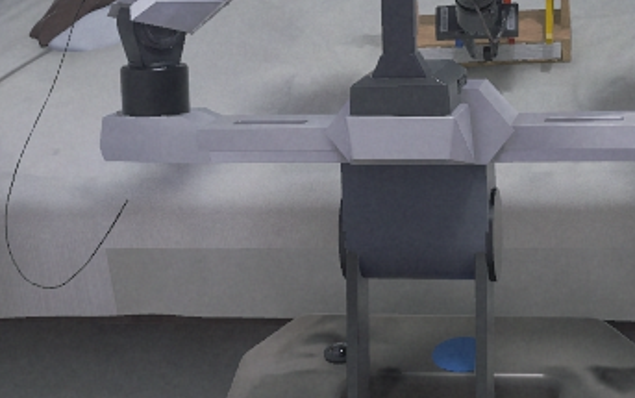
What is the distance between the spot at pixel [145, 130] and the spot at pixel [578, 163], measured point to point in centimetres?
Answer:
57 cm
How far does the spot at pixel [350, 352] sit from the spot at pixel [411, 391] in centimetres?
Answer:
12 cm
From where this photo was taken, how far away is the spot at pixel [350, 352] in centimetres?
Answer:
212 cm
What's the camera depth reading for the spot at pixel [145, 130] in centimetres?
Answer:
214 cm
